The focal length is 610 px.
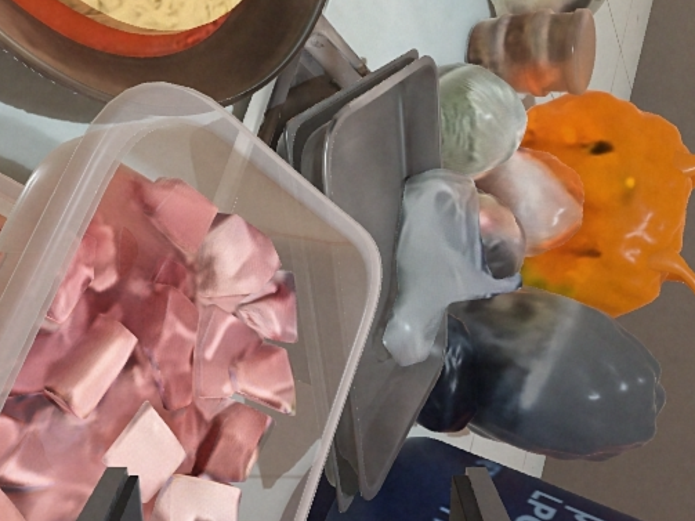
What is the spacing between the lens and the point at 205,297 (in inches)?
15.50

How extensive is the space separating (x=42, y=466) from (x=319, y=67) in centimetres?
47.1

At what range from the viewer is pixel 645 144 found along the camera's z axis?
0.960m

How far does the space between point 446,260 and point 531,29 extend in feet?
1.344

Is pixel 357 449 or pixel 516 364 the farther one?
pixel 516 364

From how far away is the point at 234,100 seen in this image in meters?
0.428

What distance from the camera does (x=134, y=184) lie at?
1.123 ft

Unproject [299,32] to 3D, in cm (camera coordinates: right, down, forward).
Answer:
(-4.0, -18.9, 48.8)

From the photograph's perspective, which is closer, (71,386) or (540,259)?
(71,386)

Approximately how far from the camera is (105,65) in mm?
385

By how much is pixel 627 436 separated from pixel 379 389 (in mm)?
395

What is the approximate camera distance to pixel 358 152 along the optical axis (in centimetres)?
58.8

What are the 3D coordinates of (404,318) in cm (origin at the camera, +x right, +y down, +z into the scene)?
(6.3, 6.3, 68.5)

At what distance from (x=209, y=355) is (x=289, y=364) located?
0.063 meters

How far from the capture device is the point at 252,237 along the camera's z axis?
406mm

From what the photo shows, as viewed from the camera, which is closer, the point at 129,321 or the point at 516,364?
the point at 129,321

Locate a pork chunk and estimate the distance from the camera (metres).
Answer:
[166, 209], 0.348 metres

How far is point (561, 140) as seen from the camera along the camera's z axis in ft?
3.298
